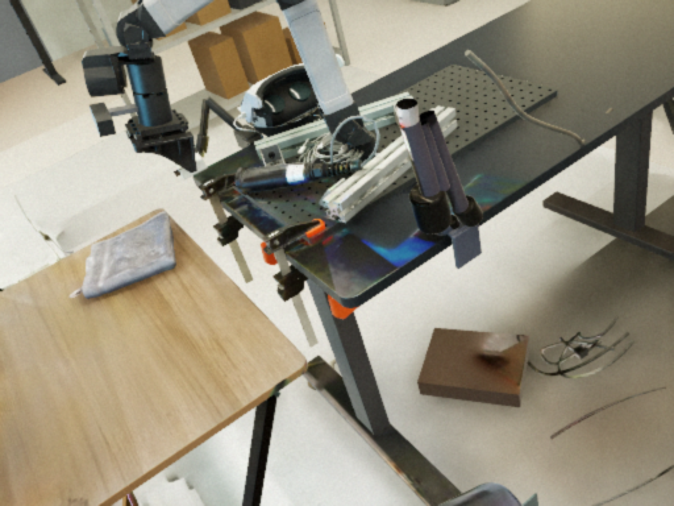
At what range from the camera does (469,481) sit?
1436mm

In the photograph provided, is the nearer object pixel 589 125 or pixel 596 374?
pixel 589 125

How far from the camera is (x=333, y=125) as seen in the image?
1107mm

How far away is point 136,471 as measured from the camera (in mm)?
793

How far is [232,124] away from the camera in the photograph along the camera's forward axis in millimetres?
1402

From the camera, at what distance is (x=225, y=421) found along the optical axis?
32.51 inches

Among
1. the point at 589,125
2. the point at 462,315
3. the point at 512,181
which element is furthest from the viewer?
the point at 462,315

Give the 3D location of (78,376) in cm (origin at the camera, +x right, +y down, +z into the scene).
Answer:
(-40.4, 19.2, 96.5)

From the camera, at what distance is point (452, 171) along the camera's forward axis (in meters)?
0.89

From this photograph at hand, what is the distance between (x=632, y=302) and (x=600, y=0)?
2.662 ft

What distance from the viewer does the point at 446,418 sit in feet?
5.20

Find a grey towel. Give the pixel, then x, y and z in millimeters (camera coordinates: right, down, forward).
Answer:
[107, 274], at (-420, 40, 1132)

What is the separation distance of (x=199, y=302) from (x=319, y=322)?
97.1cm

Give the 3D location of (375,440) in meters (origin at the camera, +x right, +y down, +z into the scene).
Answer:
(0.093, 0.451, 1.486)

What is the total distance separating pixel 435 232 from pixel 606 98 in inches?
19.95

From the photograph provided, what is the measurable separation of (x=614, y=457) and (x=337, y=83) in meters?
1.03

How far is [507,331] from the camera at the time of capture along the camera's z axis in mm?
1764

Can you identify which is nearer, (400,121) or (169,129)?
(400,121)
